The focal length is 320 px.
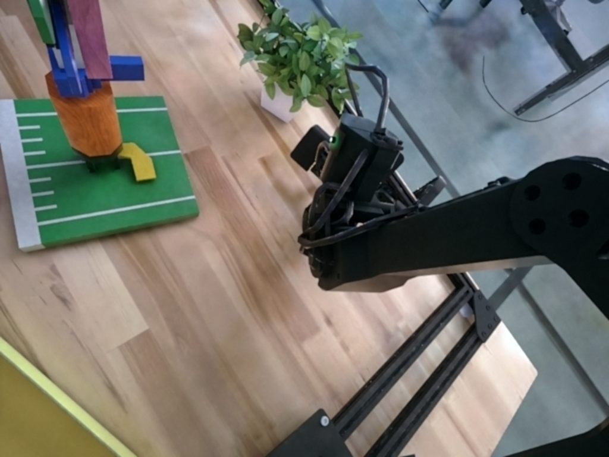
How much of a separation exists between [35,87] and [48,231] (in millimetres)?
190

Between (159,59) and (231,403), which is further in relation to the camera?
(159,59)

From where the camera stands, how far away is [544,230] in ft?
0.403

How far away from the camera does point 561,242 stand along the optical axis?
117mm

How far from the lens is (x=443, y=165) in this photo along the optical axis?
6.236 feet

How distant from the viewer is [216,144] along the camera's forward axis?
17.38 inches

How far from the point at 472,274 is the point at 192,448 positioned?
168.4 cm

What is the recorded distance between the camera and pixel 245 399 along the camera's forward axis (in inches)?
13.59

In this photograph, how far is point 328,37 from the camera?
0.364m

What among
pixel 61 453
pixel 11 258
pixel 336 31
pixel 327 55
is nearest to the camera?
pixel 61 453

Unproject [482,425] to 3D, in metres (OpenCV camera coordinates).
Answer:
(0.252, 0.278, 0.449)

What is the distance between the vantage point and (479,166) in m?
2.039

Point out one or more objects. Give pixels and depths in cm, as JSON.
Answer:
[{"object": "yellow bent block", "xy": [141, 165], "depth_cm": 36.1}, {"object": "green plant", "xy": [287, 87], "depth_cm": 38.8}]

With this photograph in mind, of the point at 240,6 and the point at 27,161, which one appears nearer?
the point at 27,161

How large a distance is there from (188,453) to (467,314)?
16.86 inches

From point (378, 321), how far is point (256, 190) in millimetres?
249

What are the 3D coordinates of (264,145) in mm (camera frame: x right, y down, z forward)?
(-59, -123, 472)

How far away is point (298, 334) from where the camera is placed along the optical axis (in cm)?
39.3
